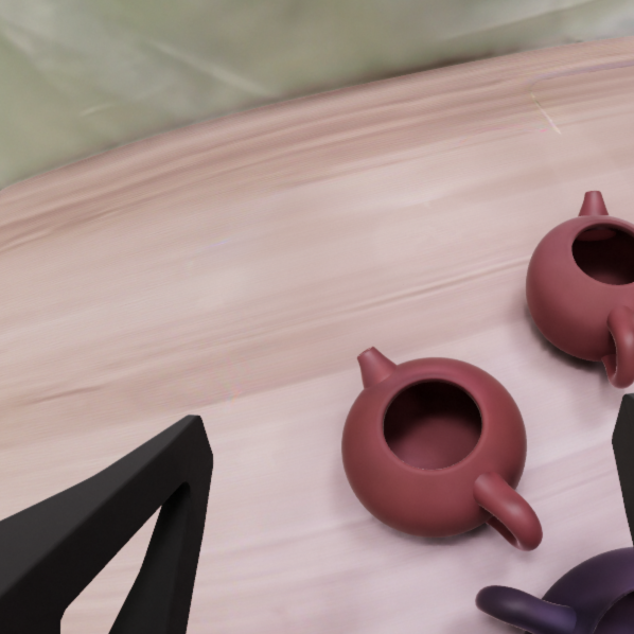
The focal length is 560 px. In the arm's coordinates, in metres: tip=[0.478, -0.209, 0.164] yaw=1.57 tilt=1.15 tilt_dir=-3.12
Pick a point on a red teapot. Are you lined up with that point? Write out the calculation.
Red teapot: pixel (585, 295)
Going straight down, the gripper lands at: (432, 555)
Gap right in the picture ≈ 0.079 m
Gap up in the picture ≈ 0.104 m
Picture right, in the arm's axes = (cos(yaw), sin(yaw)) = (cos(1.57), sin(1.57)) = (0.001, 1.000)
Picture up, in the arm's axes = (-sin(yaw), cos(yaw)) = (-1.000, 0.001)
Move = gap right * picture right + gap up * picture up = 0.079 * (0.001, 1.000) + 0.104 * (-1.000, 0.001) = (-0.104, 0.079) m
New position = tip + move = (0.478, -0.209) + (-0.104, 0.079) = (0.374, -0.130) m
Distance to move = sqrt((-0.104)^2 + 0.079^2) = 0.131 m
Lined up (within 0.02 m)? 0.131 >= 0.02, so no
